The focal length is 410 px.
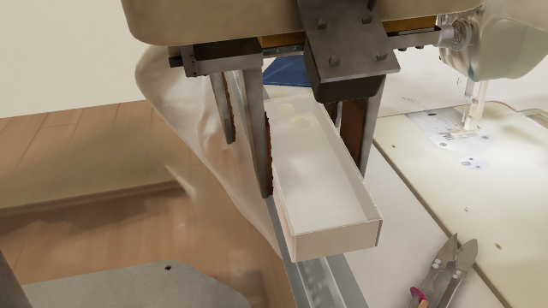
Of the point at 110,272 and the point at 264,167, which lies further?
the point at 110,272

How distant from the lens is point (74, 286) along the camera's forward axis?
0.751 meters

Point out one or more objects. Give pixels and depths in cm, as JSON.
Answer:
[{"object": "thread snips", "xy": [443, 257], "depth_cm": 28.8}]

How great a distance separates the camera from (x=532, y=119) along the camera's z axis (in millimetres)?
453

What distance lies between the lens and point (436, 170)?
38.1 centimetres

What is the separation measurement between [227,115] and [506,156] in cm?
28.2

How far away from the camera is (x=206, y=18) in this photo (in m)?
0.147

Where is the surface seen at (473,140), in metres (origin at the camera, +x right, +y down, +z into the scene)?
(0.202, -0.013, 0.422)

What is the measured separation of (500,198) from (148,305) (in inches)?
23.04

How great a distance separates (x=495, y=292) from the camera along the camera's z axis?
27.0cm

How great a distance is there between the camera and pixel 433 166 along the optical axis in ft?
1.271

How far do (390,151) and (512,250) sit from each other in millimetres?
147

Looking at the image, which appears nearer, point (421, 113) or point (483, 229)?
point (483, 229)

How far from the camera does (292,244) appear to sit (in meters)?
0.190

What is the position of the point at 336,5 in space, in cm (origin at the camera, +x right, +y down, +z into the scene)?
(2.2, -5.2, 14.6)

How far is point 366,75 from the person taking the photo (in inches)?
5.29

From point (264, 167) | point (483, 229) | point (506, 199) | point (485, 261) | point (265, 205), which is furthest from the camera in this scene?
point (265, 205)

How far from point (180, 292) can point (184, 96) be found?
52.8cm
